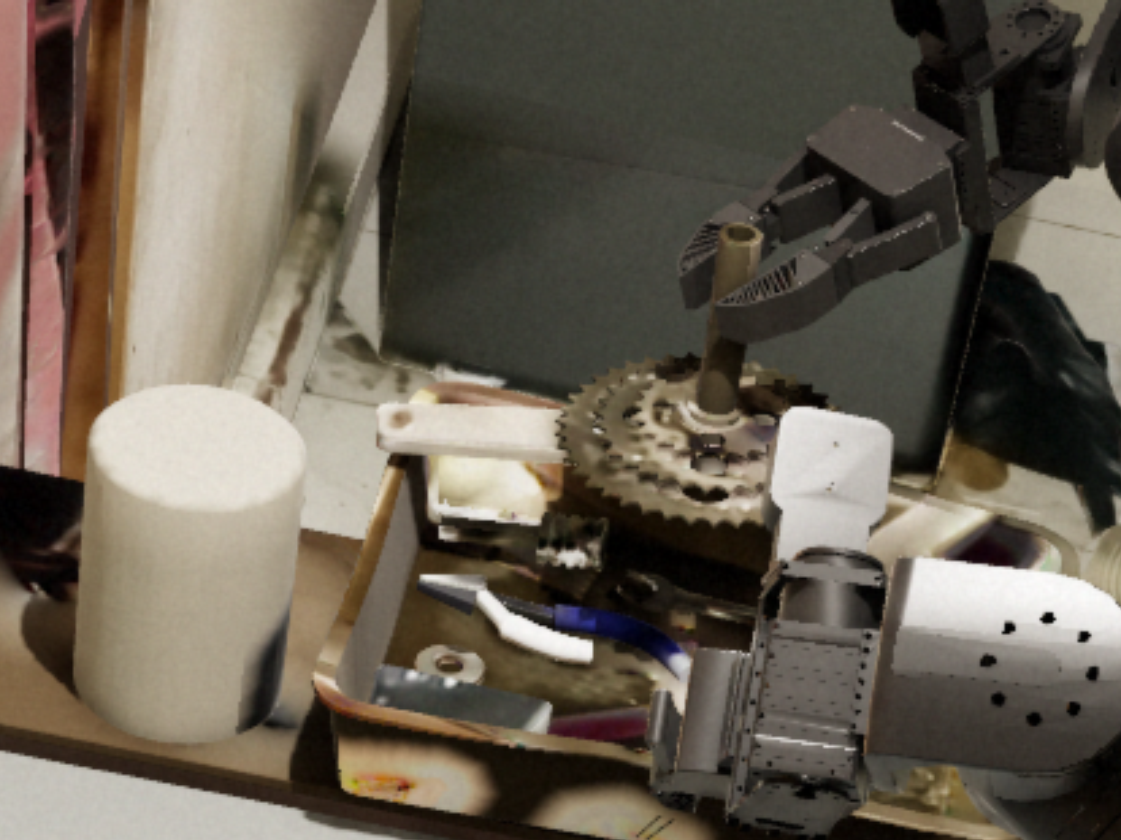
Question: Tell me how long the off-white cylinder @ column 171, row 648 is, end to end.
Answer: 0.19 m.

Question: How broad is the off-white cylinder @ column 171, row 648?
Answer: 0.11 m.

Question: If I'm looking through this camera, how far away is the chainring crankset @ column 626, row 437?
Answer: 1.94 m.

